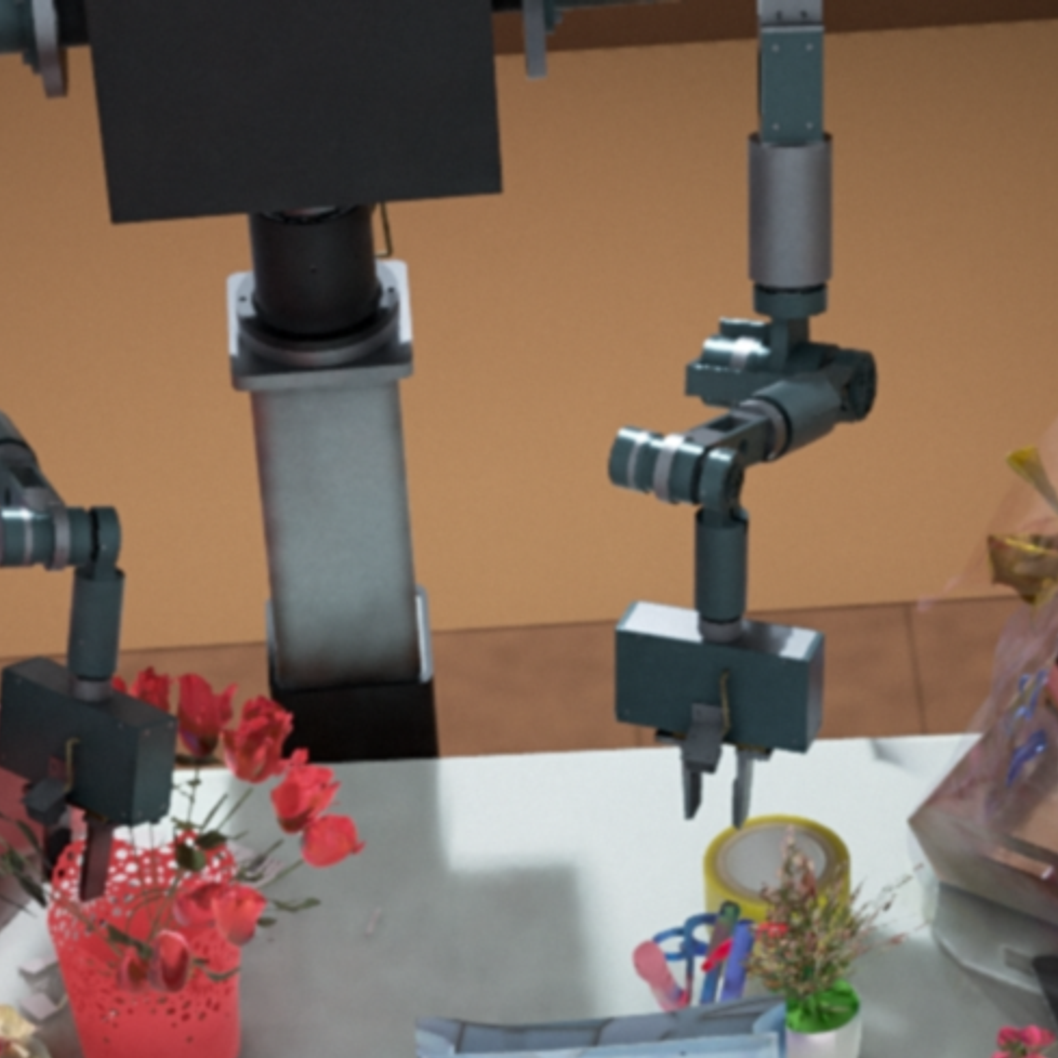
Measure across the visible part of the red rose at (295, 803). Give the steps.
Real span ≈ 5.6 cm
Endpoints: (279, 825), (322, 768)
Apparent span = √((322 − 279)² + (825 − 768)²) = 71 px
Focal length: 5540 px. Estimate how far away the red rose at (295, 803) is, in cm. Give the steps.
Depth = focal length × real span / apparent span = 5540 × 5.6 / 71 = 437.0 cm
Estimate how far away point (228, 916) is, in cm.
412.3
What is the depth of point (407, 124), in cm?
434.1
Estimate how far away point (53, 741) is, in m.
4.273
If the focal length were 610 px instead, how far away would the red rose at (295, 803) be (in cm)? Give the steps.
Depth = focal length × real span / apparent span = 610 × 5.6 / 71 = 48.1 cm
